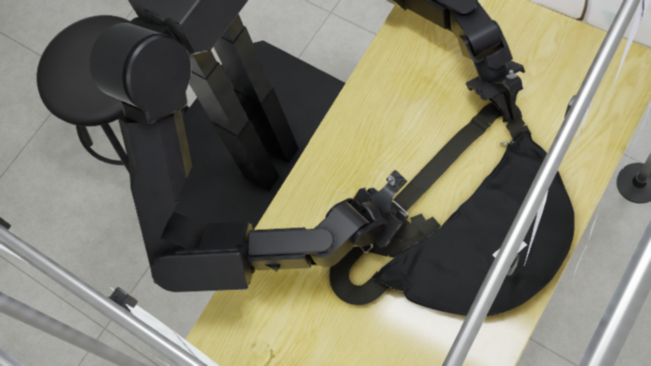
From where the camera stands, is the point at 370,30 or the black bag strap at 470,129 closer? Format: JSON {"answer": "black bag strap at 470,129"}
Say the depth of the point at 387,88. I need it in m. Roughly is fine. Format: JSON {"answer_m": 1.7}
hey which is further back, the point at 491,69 or the point at 82,120
Format: JSON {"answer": "point at 82,120"}
Please give distance of the point at 453,252 from the black bag strap at 470,129. I need it in m. Roughly is fine. Format: JSON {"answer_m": 0.3}
Measure how far the point at 491,69 and the point at 370,30 are from each other. I need it in m. Roughly is fine. Format: JSON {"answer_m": 1.1}
